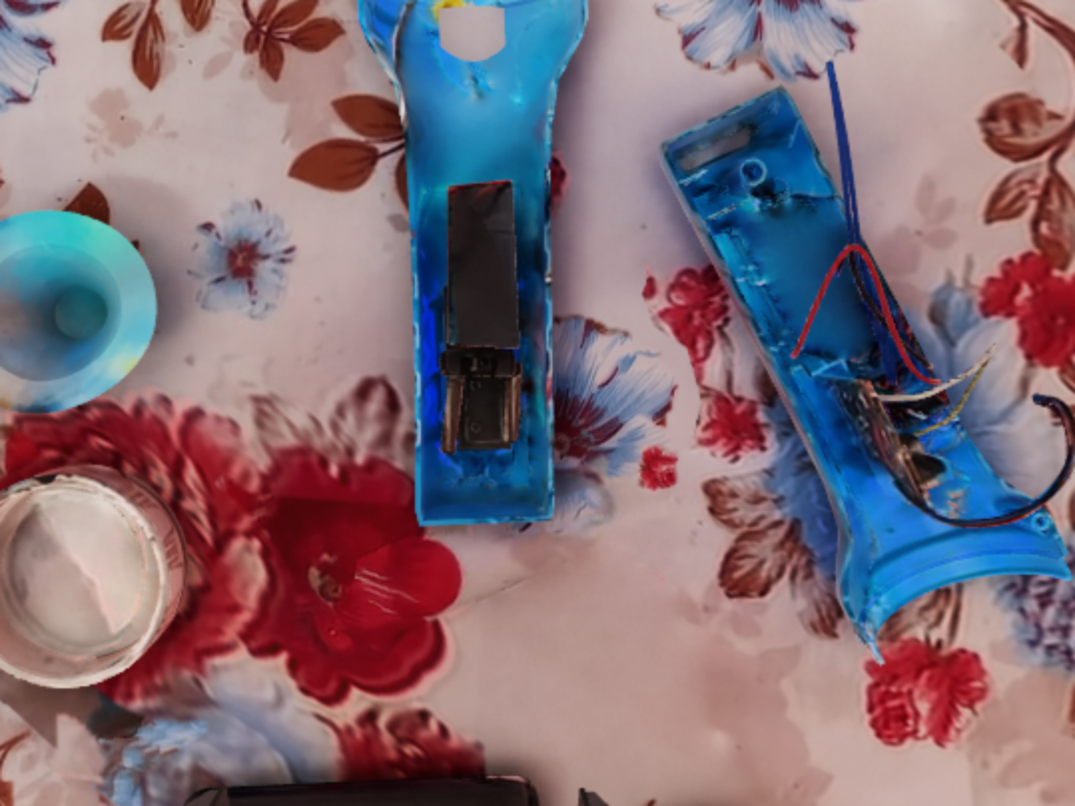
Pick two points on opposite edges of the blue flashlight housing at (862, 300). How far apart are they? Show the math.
Real span: about 15.5 cm
Edges: (769, 90), (986, 576)
Span in pixels = sqrt((986 - 769)^2 + (576 - 90)^2) = 532 px
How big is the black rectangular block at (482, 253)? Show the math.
Real span: about 4.2 cm
Edges: (482, 182), (482, 346)
Span in pixels = 346 - 182 = 164 px
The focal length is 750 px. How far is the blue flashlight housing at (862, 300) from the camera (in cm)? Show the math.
Depth = focal length * real span / span in pixels = 750 * 15.5 / 532 = 21.9 cm
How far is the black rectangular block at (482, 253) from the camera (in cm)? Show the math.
Depth = focal length * real span / span in pixels = 750 * 4.2 / 164 = 19.2 cm
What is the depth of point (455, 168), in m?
0.220
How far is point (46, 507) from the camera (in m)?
0.224
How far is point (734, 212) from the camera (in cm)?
22.4
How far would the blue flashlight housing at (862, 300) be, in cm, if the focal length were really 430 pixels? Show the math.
Depth = focal length * real span / span in pixels = 430 * 15.5 / 532 = 12.5 cm
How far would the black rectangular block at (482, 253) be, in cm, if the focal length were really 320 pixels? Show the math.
Depth = focal length * real span / span in pixels = 320 * 4.2 / 164 = 8.2 cm
